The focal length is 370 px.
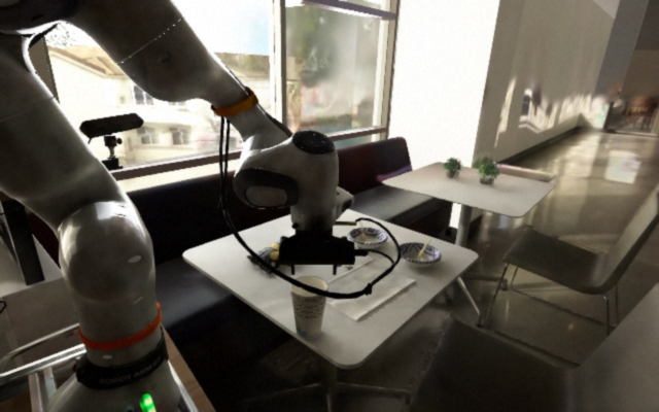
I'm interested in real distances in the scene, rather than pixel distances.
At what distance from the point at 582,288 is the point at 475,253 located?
2.678 feet

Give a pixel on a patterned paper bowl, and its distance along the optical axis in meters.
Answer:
(413, 248), 1.299 meters

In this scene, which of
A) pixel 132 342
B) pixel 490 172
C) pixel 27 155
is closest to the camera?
pixel 27 155

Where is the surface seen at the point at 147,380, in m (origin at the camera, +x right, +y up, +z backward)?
(-0.294, -0.282, -0.590)

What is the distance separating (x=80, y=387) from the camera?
0.567 m

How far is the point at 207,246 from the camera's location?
1302 mm

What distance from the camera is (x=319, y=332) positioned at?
882mm

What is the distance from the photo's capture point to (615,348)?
1.049m

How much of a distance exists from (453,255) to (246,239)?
0.756 metres

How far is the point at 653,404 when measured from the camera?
0.781 m

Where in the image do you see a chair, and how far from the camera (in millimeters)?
[538, 258], 1918 millimeters

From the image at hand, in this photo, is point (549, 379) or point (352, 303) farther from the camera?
point (549, 379)

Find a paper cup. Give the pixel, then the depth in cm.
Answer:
[304,322], 84.7 cm

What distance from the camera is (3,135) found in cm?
40.2

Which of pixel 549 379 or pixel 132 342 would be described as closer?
pixel 132 342

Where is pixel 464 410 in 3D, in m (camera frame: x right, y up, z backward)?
(0.384, -0.580, -1.037)

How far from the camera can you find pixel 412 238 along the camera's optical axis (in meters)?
1.425

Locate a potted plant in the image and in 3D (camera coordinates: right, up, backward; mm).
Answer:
(487,179), at (899, 149, -2077)

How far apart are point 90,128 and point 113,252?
57.5 centimetres

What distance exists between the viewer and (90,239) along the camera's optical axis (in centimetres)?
43.7

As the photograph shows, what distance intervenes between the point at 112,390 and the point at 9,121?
41.3 centimetres
